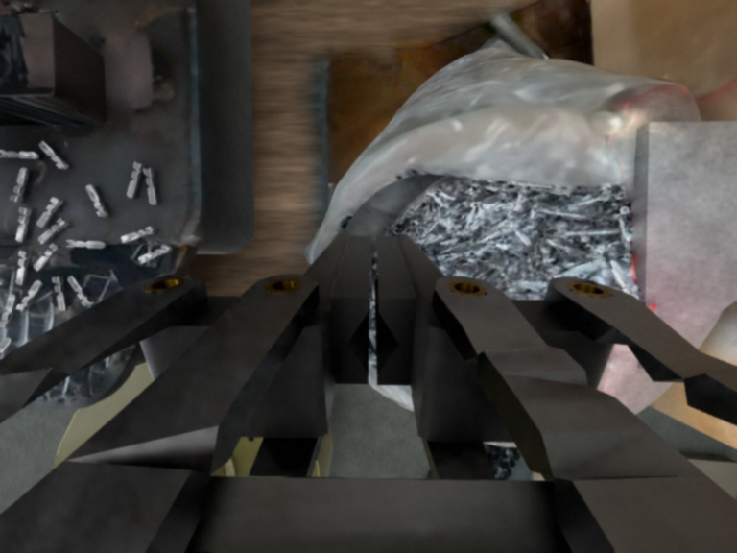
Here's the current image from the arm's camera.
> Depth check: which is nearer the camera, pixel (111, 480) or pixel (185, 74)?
Pixel (111, 480).
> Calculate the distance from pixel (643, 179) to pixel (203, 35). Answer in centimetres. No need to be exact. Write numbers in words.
Twenty-one centimetres.
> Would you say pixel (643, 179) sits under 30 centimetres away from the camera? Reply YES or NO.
YES.
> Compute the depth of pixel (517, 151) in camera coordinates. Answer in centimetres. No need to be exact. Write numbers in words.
Twelve centimetres.
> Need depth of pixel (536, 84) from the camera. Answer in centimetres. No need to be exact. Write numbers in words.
Twelve centimetres.
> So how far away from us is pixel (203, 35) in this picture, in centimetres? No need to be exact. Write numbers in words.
Fourteen centimetres.
